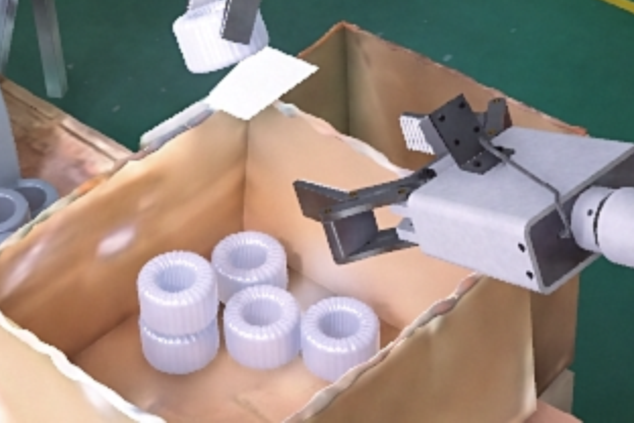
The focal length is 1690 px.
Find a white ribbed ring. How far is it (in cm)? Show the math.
Pixel: (267, 332)
Endpoints: (262, 284), (262, 369)
Apparent size = 369 - 284 = 85 px
Real size ~ 7.1 cm
Distance = focal length * real size / apparent size = 1690 * 7.1 / 85 = 141.2 cm
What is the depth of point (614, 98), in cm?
283.2
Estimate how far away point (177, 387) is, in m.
1.403
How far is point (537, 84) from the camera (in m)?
2.880
